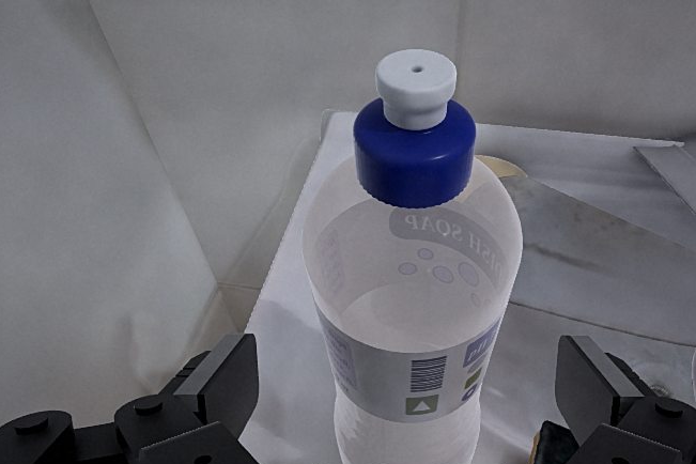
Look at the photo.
fingertip-to-surface at column 349, row 128 distance (centimetres)	27.0
in-hand camera vertical offset from the gripper's centerline to the surface at column 670, row 184 (centimetres)	up by 3.3
the surface at column 670, row 184 horizontal offset from tool tip (centimetres)	right by 17.1
the surface at column 670, row 184 depth from viewpoint (centimetres)	32.7
